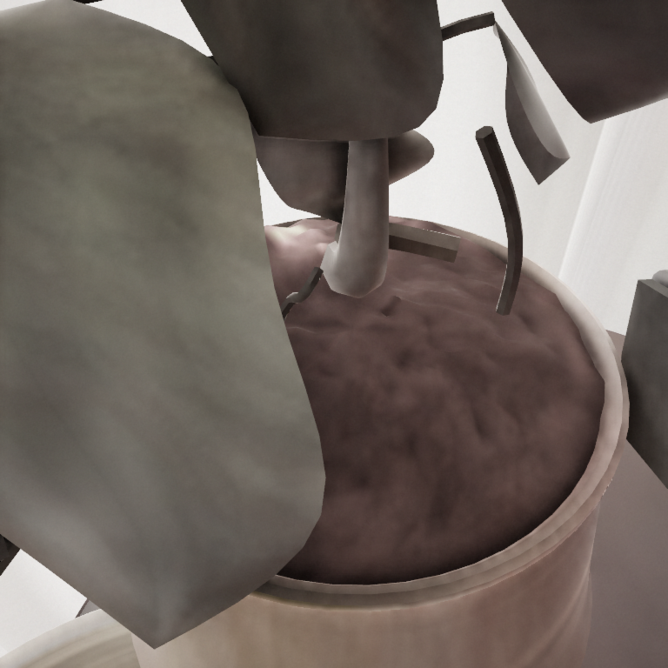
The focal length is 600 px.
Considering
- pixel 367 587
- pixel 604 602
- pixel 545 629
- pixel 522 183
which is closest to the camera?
pixel 367 587

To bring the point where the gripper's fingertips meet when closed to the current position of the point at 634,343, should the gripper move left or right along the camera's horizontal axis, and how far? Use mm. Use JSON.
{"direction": "right", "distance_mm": 41}

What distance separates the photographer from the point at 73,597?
222 millimetres

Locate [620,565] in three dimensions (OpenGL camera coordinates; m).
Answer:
(0.109, -0.088, -0.228)

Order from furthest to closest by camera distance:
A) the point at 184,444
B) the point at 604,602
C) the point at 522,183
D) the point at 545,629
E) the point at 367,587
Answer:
the point at 522,183, the point at 604,602, the point at 545,629, the point at 367,587, the point at 184,444

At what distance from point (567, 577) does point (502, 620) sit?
14 millimetres

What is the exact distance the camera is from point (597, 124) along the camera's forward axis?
0.351 metres

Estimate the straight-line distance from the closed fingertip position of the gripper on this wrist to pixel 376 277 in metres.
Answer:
0.022

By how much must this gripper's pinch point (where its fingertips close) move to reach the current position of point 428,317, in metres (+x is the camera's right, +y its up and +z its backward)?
(0.012, 0.007, -0.001)

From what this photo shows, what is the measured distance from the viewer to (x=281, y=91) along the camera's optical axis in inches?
1.48

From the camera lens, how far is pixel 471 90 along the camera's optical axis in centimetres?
29.8

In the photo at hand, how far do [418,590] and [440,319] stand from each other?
0.041m

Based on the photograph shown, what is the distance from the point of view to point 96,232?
3.1 centimetres

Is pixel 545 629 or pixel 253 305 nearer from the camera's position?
pixel 253 305

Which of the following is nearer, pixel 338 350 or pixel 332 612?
pixel 332 612

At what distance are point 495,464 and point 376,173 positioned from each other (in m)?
0.040

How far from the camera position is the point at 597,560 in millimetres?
229

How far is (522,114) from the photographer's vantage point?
7.2 centimetres

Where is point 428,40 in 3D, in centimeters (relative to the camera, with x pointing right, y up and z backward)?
(0.7, 2.1, -4.4)

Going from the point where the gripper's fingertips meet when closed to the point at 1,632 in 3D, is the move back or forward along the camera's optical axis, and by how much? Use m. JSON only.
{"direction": "forward", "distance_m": 0.117}

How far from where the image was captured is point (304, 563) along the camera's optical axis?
7.2cm

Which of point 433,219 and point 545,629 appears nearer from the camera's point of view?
point 545,629

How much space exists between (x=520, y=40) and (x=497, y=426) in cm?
26.3

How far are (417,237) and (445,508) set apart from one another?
36 mm

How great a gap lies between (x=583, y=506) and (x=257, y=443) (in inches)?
2.06

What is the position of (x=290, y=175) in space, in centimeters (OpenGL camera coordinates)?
(-0.5, 1.8, -6.8)

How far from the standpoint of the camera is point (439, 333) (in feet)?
0.299
